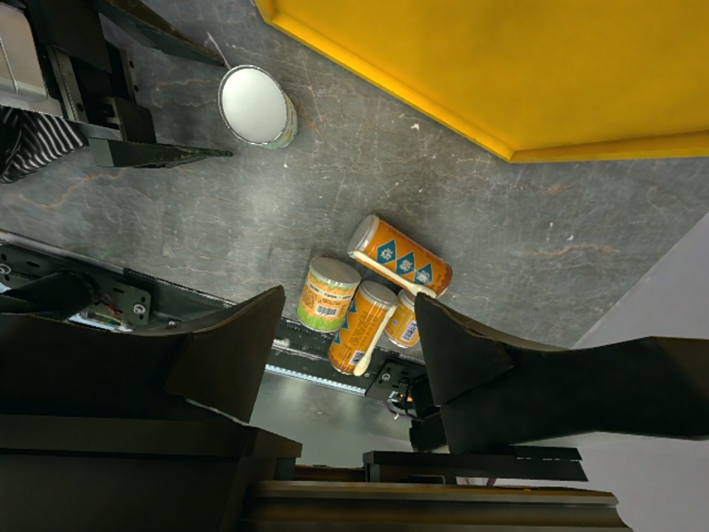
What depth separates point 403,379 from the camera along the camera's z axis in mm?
428

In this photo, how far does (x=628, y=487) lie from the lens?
1.270 feet

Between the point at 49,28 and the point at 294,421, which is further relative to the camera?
the point at 294,421

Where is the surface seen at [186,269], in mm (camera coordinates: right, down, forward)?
(-268, 6, 359)

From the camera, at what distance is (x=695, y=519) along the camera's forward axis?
32.5 centimetres

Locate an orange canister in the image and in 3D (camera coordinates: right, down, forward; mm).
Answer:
[428, 272], at (102, 8, 313)

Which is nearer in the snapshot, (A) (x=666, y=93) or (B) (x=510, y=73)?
(A) (x=666, y=93)

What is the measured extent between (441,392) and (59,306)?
1.531 feet

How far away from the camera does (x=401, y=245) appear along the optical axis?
30.2 centimetres

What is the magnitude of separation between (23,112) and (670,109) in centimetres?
60.3

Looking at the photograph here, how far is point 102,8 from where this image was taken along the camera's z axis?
0.587 ft

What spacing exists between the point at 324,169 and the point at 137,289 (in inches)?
13.28

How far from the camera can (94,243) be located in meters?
0.335

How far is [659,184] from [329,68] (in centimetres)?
52.0

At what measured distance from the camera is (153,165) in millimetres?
249

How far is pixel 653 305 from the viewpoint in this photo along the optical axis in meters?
0.432

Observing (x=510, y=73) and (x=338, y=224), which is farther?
(x=338, y=224)

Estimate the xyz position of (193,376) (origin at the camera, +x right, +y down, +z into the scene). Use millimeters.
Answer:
(-50, 34, 70)
